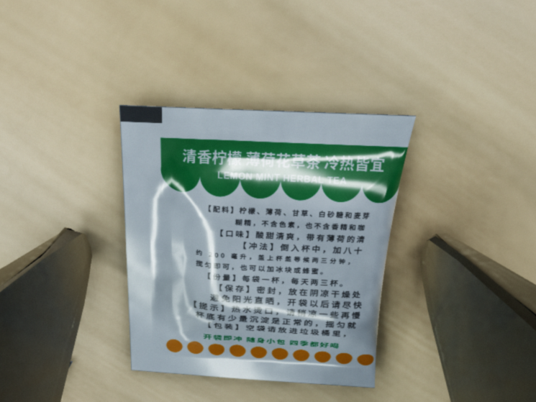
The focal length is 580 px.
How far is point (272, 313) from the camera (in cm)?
15.0
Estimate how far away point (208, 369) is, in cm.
16.3
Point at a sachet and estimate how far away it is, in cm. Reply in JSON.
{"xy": [262, 289], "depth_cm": 14.7}
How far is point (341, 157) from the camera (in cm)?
13.7
